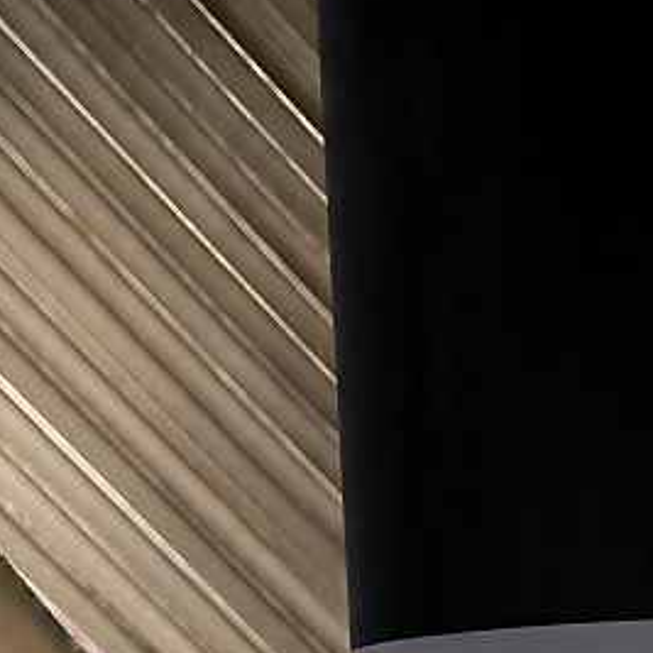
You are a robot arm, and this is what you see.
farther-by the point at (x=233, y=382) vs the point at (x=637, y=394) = 12.4 cm.
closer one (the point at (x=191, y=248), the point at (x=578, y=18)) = The point at (x=578, y=18).
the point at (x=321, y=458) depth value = 16.7 cm.
